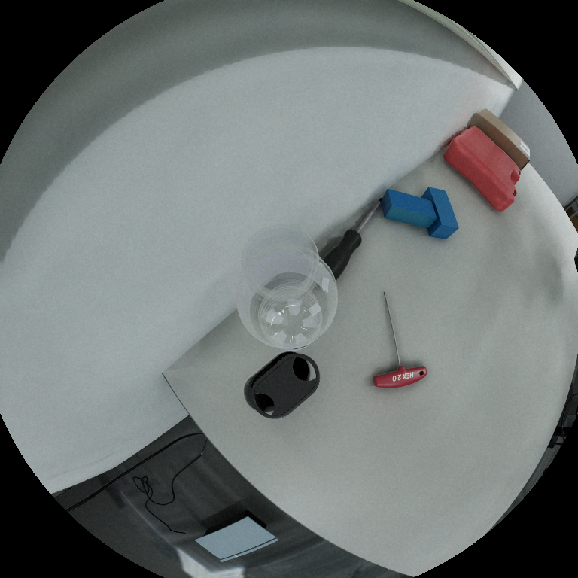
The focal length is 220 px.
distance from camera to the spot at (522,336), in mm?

241

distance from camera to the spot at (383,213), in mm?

315

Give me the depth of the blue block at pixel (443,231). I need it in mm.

281

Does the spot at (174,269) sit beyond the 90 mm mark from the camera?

yes

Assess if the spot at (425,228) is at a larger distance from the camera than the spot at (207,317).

yes

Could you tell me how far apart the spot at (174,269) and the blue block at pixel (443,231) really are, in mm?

370

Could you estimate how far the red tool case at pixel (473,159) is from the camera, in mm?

298

